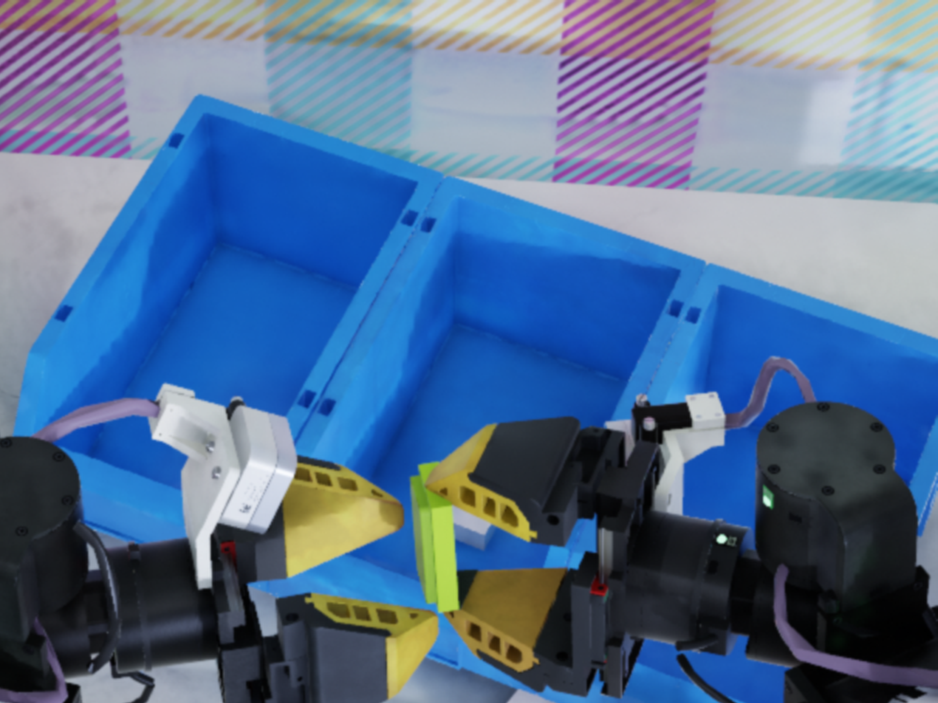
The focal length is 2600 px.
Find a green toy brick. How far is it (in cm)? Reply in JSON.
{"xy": [443, 550], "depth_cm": 117.3}
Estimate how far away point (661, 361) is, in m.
1.352
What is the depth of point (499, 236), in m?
1.432
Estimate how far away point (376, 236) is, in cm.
147.9
